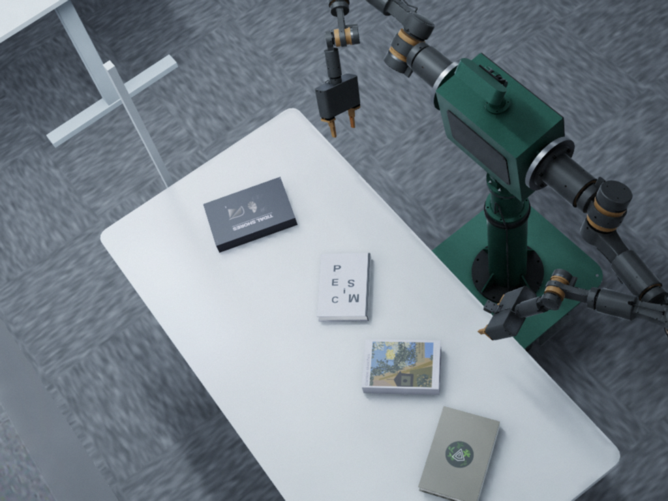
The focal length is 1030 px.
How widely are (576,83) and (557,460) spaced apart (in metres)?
2.00

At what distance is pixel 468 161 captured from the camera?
13.655 ft

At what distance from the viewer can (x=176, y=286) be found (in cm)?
323.3

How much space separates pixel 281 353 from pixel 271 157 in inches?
28.36

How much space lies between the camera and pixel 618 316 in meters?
2.50

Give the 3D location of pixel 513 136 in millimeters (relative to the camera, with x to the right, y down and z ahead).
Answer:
(472, -301, 2697)

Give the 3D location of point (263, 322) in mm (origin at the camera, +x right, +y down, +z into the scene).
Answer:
(-213, 219, 3122)

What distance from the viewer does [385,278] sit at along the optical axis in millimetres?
3137

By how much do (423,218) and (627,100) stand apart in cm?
98.7

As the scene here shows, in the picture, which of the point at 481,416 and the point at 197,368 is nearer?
the point at 481,416

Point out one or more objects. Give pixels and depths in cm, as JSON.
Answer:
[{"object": "black book", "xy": [237, 227], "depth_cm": 325.6}, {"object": "grey book", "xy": [457, 480], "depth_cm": 275.4}, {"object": "picture cover book", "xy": [412, 361], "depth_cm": 293.7}, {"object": "white lettered book", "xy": [338, 273], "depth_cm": 313.0}]

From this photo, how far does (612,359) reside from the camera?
143.67 inches

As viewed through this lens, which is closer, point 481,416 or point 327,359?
point 481,416

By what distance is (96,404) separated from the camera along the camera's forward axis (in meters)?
3.86

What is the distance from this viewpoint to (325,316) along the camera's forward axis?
3.06 metres

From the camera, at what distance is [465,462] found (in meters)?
2.78

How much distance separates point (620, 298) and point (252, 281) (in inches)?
46.81

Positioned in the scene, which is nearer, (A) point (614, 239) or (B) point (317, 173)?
(A) point (614, 239)
